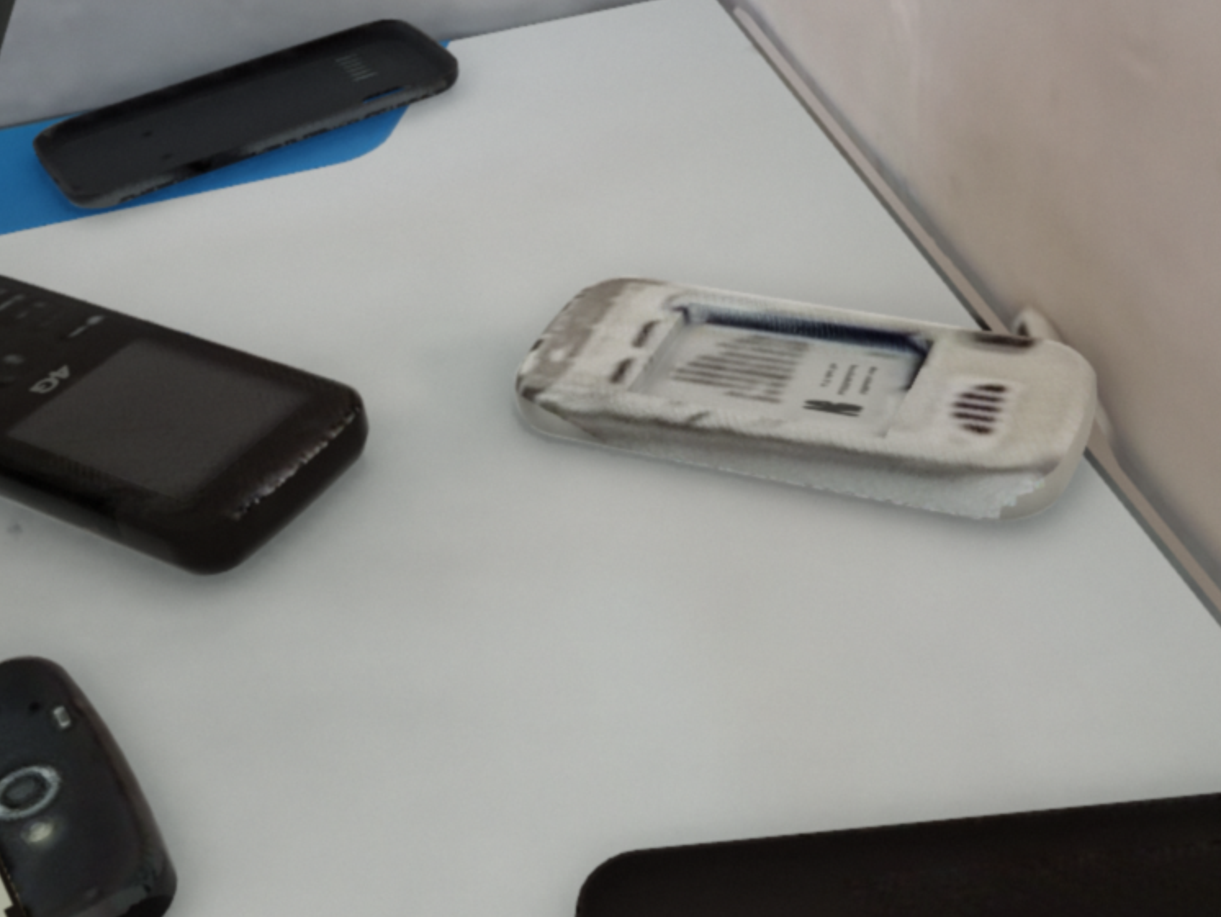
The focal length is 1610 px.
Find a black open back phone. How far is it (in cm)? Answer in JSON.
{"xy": [61, 816], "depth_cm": 26.1}
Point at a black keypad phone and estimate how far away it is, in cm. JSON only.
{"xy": [87, 375], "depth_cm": 35.0}
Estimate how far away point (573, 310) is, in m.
0.360
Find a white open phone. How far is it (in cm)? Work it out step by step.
Position in the image: (727, 406)
Endpoints: (527, 353), (1086, 441)
Apparent span = sqrt((1086 - 527)^2 + (441 - 353)^2) = 566 px
Real span ≈ 11.9 cm
Distance = focal length * real span / apparent span = 1610 * 11.9 / 566 = 33.8 cm
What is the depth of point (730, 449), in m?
0.323
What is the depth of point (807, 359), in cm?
34.5
